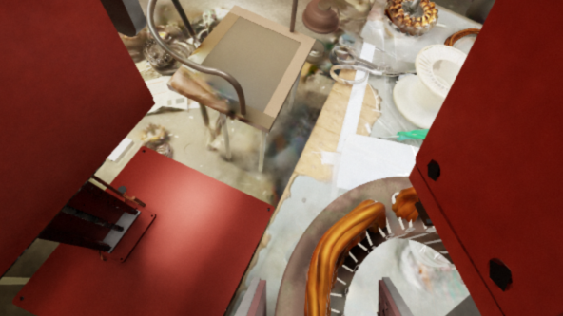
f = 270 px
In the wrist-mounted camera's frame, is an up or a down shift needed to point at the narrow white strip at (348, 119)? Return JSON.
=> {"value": "up"}
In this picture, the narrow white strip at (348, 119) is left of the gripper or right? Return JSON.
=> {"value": "right"}
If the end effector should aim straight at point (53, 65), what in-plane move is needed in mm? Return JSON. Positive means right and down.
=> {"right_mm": -184, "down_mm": -127}
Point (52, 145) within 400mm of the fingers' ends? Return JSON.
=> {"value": true}
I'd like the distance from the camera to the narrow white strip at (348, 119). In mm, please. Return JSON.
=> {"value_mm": 527}
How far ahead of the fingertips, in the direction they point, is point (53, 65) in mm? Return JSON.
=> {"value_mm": 61}
